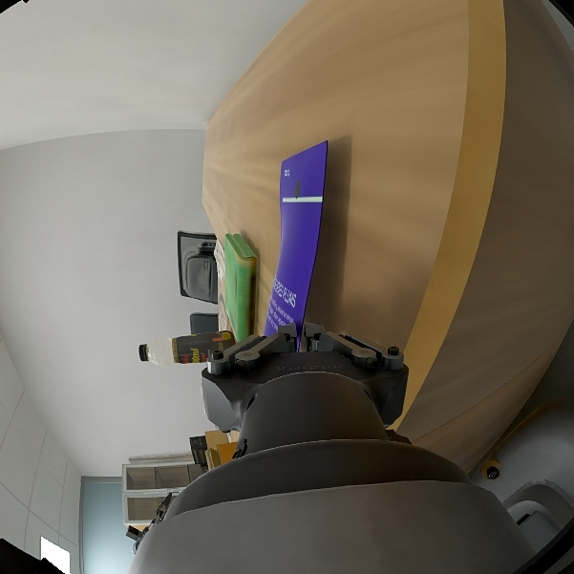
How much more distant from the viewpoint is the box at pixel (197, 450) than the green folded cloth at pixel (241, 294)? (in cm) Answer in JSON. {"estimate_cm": 60.1}
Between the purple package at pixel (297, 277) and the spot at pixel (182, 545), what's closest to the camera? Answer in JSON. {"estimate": "spot at pixel (182, 545)"}
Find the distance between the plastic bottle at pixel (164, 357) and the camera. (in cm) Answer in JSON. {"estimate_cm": 57.6}
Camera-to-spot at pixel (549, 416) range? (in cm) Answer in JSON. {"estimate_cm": 39.6}
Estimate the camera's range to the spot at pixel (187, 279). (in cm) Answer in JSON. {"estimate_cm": 152.6}
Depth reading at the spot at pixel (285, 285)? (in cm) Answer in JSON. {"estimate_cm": 24.2}
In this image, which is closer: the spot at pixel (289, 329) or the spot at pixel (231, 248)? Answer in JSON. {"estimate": "spot at pixel (289, 329)"}
